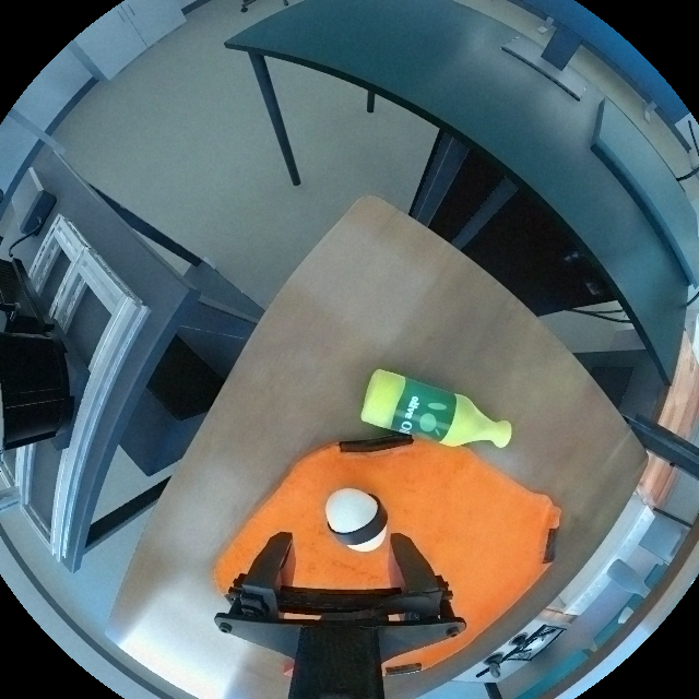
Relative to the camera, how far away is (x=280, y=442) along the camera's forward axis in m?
0.193

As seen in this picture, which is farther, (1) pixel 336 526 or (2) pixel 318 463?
(2) pixel 318 463

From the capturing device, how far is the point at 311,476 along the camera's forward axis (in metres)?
0.189

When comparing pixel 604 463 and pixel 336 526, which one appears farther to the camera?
pixel 604 463

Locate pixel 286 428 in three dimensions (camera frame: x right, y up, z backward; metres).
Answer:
(-0.044, -0.056, -0.193)

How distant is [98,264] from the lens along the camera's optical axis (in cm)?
16.5

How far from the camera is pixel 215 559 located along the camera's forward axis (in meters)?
0.189

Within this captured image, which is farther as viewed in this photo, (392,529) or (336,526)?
(392,529)

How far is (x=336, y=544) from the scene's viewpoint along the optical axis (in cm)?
18.7

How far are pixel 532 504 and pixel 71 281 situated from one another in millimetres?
447

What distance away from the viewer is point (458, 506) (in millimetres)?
187

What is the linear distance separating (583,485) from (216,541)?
341 millimetres

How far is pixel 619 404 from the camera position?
50.0cm

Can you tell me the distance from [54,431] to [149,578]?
0.641 feet

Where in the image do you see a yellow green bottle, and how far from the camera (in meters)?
(448, 415), 0.160 meters

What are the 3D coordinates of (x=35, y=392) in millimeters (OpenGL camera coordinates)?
(-215, -30, -109)

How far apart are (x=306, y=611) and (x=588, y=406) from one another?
0.261m

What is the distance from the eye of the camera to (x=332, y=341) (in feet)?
0.639

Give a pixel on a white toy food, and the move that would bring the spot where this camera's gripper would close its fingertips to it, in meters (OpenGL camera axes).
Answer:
[366,533], offset (0.014, 0.000, -0.017)
